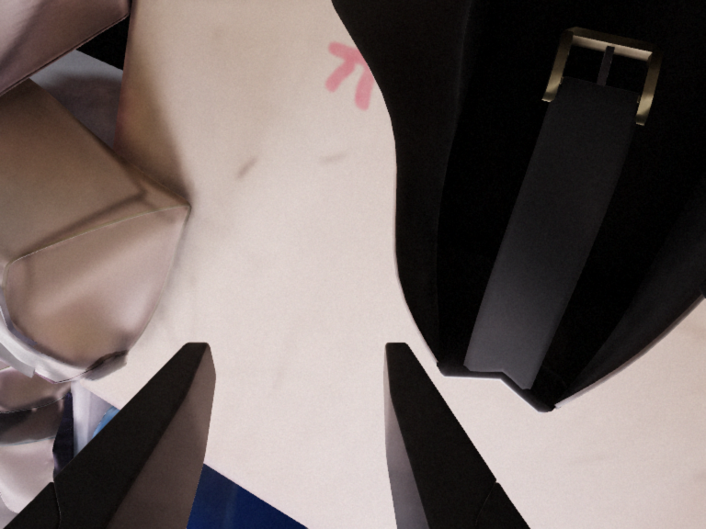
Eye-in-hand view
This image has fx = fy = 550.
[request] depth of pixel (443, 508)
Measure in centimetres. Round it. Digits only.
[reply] 7
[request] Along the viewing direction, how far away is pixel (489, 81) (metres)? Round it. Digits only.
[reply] 0.26
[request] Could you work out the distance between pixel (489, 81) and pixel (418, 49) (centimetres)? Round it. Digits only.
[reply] 10
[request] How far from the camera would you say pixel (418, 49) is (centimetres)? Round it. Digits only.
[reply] 17
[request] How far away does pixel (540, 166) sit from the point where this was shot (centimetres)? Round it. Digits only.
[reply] 16
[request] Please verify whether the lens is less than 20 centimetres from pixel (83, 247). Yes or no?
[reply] No
